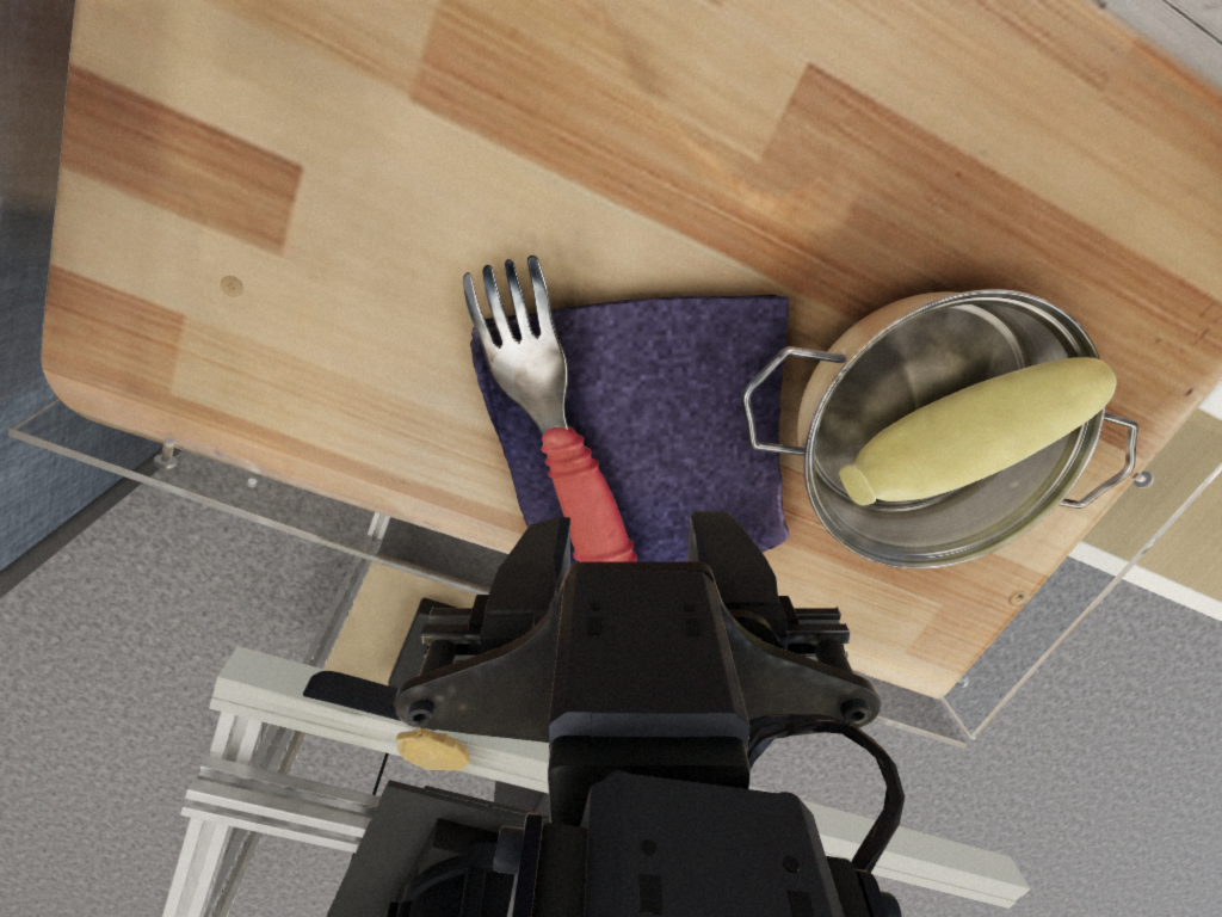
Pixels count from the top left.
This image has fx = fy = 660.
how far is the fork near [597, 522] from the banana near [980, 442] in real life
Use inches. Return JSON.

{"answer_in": 5.2}

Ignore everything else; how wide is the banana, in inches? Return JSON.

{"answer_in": 1.2}

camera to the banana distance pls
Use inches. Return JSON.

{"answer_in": 8.7}

